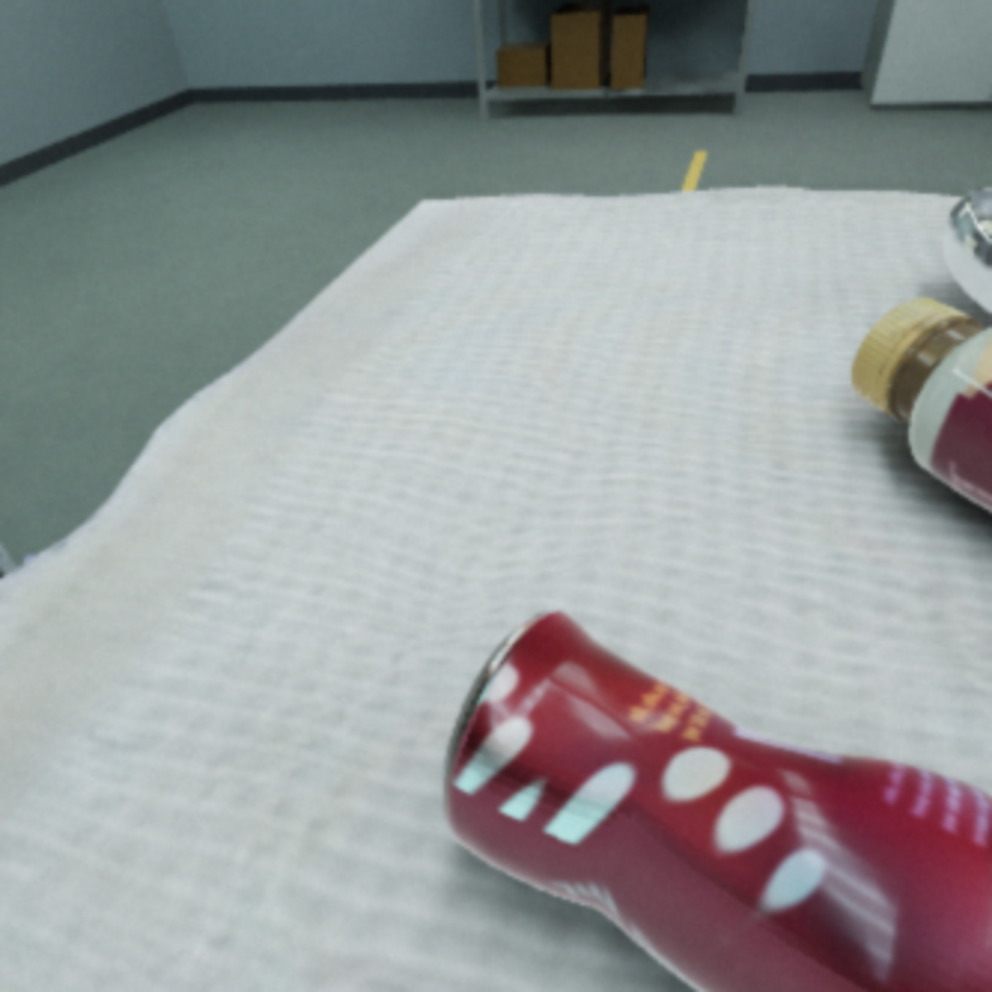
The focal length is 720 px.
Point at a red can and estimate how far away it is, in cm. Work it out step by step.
Location: (594, 776)
Edges: (691, 985), (810, 748)
Size in the image = √((810 - 691)² + (985 - 748)²) = 265 px
True size ≈ 4.2 cm
Distance from the camera = focal length × true size / size in the image = 720 × 4.2 / 265 = 11.4 cm
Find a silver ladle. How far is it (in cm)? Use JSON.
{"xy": [978, 236], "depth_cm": 28.6}
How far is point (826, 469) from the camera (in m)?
0.247
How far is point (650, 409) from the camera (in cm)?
28.3
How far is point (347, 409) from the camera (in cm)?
30.2
